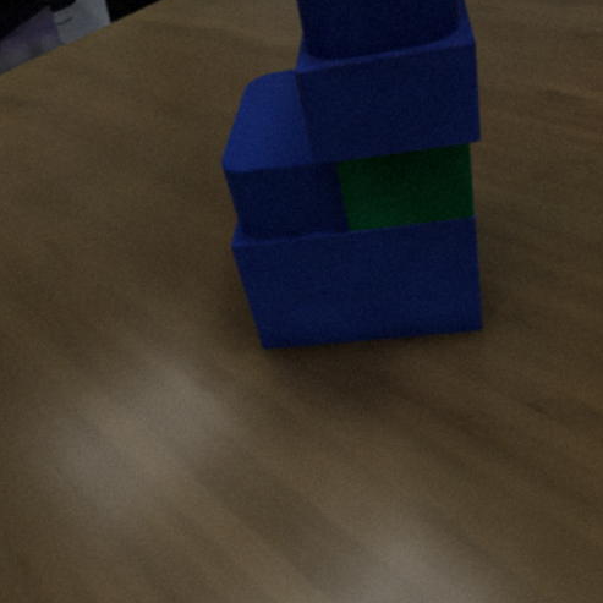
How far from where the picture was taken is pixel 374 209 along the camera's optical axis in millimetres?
184

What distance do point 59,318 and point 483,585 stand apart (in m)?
0.164

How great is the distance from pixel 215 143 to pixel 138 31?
0.200 metres

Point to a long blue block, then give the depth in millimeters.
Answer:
(354,14), 124 millimeters

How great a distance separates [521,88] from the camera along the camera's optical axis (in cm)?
31.3

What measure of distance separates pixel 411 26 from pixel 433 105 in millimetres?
14

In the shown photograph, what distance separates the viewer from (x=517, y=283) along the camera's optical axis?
220 millimetres

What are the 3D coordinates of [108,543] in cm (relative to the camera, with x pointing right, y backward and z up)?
(-4.6, -17.7, -5.8)

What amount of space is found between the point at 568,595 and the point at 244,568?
0.067 metres

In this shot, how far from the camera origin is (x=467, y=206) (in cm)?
18.1

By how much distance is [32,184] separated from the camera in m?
0.338

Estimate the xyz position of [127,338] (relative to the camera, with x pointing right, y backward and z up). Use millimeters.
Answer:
(-55, -236, -12)

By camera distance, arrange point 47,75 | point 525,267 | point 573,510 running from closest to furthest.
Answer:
point 573,510, point 525,267, point 47,75

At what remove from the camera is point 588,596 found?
14.6cm

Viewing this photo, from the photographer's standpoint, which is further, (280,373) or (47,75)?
(47,75)

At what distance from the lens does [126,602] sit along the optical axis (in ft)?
0.537

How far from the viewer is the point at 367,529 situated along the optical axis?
0.546ft

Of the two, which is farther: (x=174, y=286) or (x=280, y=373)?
(x=174, y=286)
